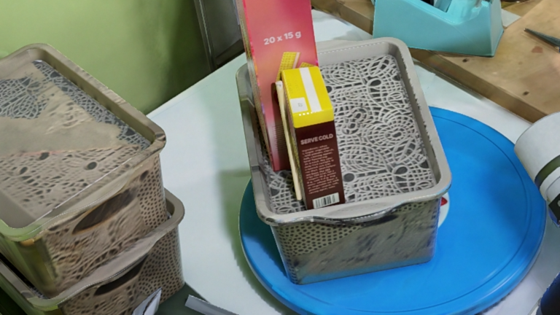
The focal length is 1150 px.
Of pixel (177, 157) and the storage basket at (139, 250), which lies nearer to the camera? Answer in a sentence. Between pixel (177, 157) and the storage basket at (139, 250), the one more in the foreground is the storage basket at (139, 250).
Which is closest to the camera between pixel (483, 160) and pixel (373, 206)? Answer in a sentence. Of the two, pixel (483, 160) and pixel (373, 206), the one nearest the camera is pixel (373, 206).
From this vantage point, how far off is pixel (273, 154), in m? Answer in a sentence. Pixel (273, 154) sits 1.114 m from the camera.
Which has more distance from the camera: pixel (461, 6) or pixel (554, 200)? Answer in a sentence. Of pixel (554, 200) and pixel (461, 6), the one with the larger depth is pixel (461, 6).
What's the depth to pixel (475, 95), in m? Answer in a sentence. Pixel (475, 95) is at a depth of 1.421 m.
